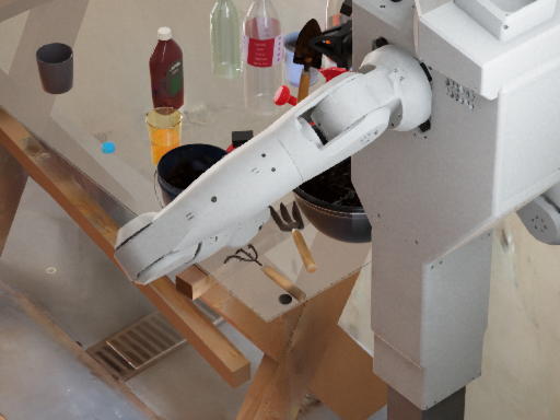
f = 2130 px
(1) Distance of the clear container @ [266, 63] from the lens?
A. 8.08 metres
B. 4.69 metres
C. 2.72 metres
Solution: B. 4.69 metres
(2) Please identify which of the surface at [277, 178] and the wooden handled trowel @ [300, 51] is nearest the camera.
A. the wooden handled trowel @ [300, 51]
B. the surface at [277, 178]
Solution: B. the surface at [277, 178]
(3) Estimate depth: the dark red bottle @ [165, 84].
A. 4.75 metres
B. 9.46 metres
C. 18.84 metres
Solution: A. 4.75 metres
